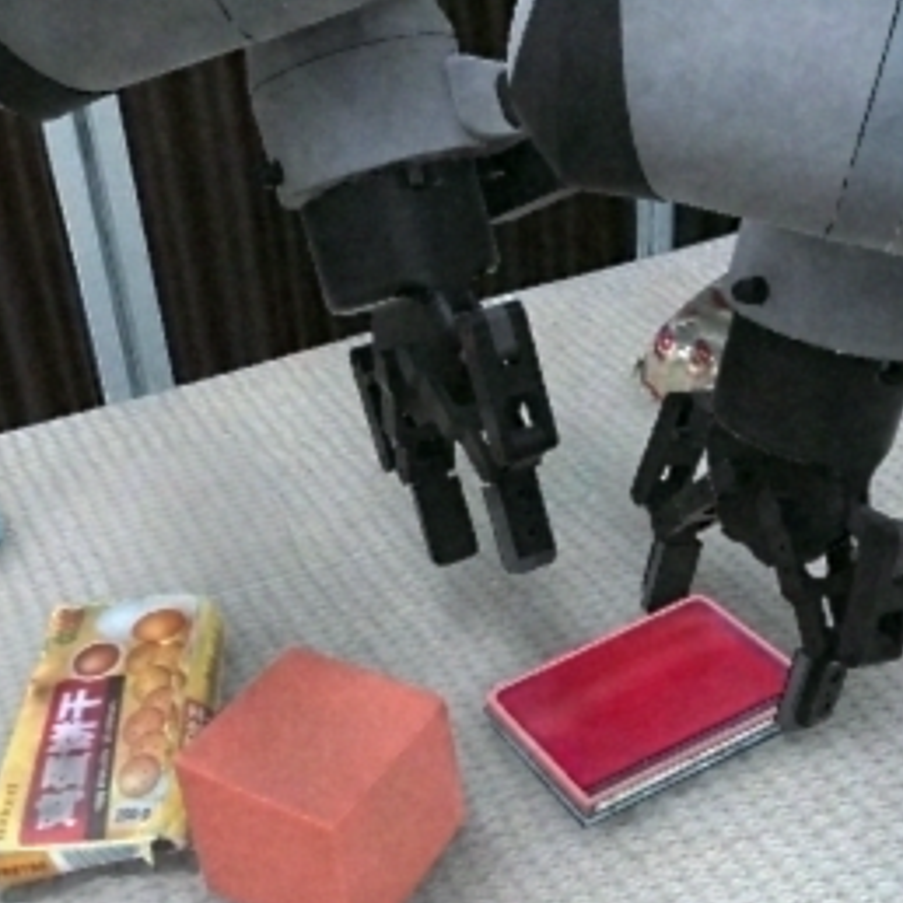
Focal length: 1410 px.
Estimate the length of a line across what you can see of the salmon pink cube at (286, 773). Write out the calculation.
Physical span ≈ 10.4 cm
Edges: (201, 731), (440, 851)
Span in the image = sqrt((440 - 201)^2 + (851 - 731)^2) = 267 px
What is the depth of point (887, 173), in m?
0.41
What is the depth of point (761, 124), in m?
0.41
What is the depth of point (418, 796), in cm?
52.0
